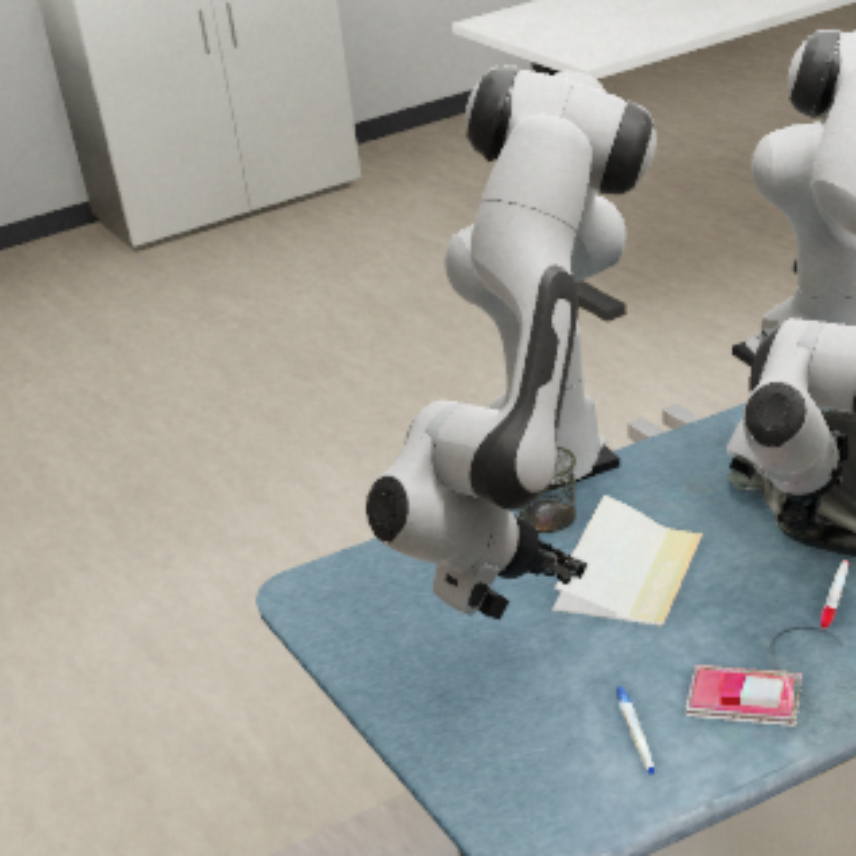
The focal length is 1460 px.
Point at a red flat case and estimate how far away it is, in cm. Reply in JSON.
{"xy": [703, 676], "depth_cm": 175.1}
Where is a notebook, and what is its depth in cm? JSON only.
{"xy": [642, 569], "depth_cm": 194.6}
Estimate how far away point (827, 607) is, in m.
1.825
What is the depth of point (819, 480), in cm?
173.8
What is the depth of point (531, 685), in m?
1.793
